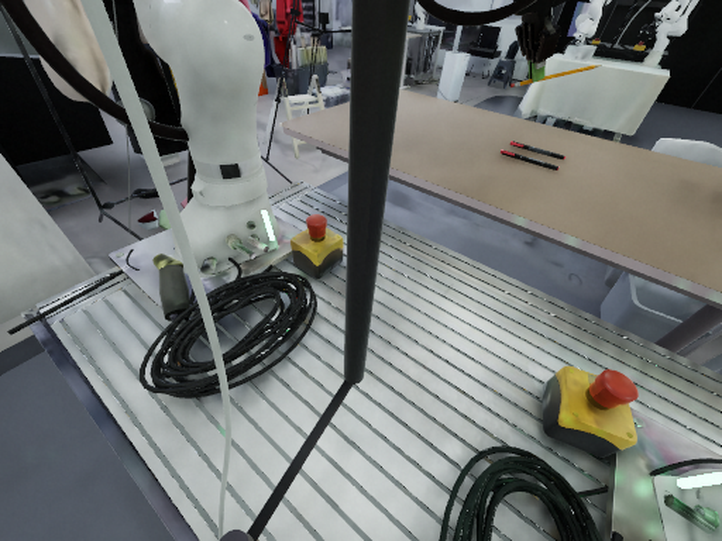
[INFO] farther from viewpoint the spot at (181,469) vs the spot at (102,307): The spot at (102,307).
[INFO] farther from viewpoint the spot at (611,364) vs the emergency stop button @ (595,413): The spot at (611,364).
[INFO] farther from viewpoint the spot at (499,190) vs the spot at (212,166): The spot at (499,190).
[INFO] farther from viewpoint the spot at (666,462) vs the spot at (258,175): The spot at (258,175).
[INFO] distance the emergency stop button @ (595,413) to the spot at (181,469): 48.9 centimetres.
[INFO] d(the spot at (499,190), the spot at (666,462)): 46.5 centimetres.
